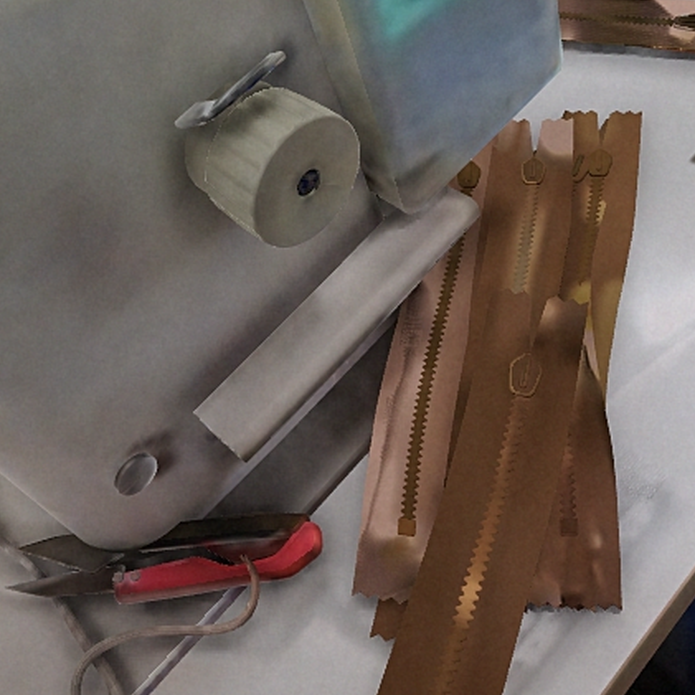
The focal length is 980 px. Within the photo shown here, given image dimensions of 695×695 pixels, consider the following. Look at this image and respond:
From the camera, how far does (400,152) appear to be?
291 mm

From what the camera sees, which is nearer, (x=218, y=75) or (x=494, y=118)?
(x=218, y=75)

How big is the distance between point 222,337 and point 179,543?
0.266 feet

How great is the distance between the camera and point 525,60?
0.312 m

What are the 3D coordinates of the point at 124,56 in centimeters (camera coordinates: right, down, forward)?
(-5.2, -6.8, 22.8)

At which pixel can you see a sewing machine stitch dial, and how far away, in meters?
[233, 157], 0.243 meters

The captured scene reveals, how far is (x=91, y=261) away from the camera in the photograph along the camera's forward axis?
254 millimetres

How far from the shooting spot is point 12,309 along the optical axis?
0.805ft

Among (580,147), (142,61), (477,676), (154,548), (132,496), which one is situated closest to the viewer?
(142,61)

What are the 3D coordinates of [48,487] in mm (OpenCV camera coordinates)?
(-90, 42, 303)

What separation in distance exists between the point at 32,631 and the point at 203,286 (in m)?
0.147

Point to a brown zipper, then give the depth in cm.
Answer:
[489, 547], 27.8 cm

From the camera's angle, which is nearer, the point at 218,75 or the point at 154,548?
the point at 218,75

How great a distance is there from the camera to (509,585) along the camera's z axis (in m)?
0.272

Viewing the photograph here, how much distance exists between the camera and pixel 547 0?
30.4 centimetres

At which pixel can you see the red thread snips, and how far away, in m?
(269, 552), 0.341 m

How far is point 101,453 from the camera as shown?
29.9 centimetres

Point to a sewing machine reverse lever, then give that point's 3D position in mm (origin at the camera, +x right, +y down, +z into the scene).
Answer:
(284, 367), at (-19, 6, 298)

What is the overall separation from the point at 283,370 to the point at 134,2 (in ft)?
0.387

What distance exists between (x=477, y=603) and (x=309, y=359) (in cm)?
8.5

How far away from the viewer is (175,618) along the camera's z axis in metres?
0.341
